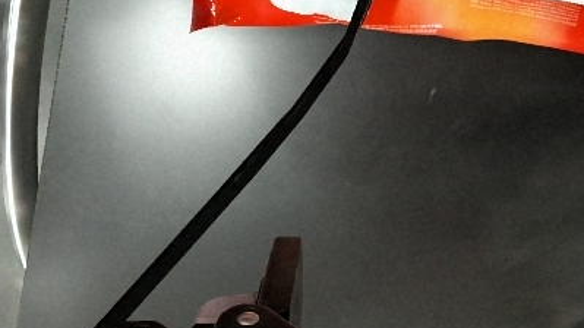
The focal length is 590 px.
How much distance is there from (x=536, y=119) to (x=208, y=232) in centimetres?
22.0

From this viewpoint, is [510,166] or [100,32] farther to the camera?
[510,166]

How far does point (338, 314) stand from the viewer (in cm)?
44.7

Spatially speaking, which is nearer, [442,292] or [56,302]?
[442,292]

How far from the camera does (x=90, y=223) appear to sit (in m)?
0.408

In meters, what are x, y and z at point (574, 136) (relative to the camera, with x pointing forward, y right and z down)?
(0.328, 0.161, -0.016)

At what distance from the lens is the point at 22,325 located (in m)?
0.490

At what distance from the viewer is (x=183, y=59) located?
0.323m

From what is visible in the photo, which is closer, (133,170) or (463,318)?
(133,170)

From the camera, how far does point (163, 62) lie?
0.326 metres

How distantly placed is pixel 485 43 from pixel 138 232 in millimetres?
253

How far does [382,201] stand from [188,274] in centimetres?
15.7

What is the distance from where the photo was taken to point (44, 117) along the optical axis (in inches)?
57.18

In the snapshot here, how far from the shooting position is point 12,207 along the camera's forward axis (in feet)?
1.686

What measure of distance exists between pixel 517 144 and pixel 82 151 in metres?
0.257

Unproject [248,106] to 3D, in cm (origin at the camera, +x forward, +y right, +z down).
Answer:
(33.7, -2.4, -3.2)

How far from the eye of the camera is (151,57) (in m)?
0.325

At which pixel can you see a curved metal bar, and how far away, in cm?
(30, 34), 41.9 cm
